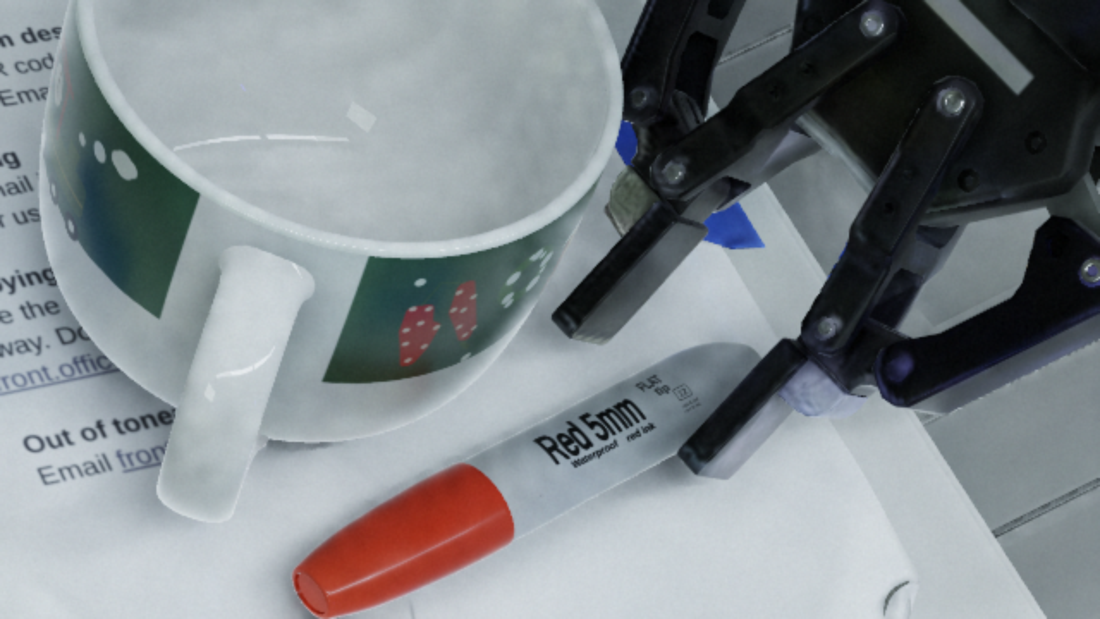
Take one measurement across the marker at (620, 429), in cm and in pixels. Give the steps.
Actual span ≈ 2.1 cm
Edges: (601, 390), (642, 471)
Span in the image = sqrt((642 - 601)^2 + (471 - 390)^2) = 91 px
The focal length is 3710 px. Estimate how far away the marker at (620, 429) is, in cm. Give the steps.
Distance = focal length * actual span / span in the image = 3710 * 2.1 / 91 = 85.6 cm
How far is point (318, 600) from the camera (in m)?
0.790
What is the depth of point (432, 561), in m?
0.799
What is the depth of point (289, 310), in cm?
74.7
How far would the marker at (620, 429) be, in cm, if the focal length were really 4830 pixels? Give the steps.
Distance = focal length * actual span / span in the image = 4830 * 2.1 / 91 = 111.5 cm
